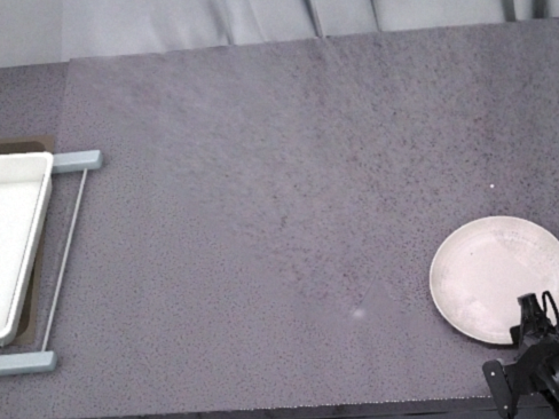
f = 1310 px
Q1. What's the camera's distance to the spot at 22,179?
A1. about 2.00 meters

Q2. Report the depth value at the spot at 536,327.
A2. about 1.65 meters

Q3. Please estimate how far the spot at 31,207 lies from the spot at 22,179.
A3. about 0.05 meters

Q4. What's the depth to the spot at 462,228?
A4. about 1.84 meters

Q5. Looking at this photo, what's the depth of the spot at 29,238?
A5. about 1.89 meters

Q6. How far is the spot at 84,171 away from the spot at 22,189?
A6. about 0.10 meters

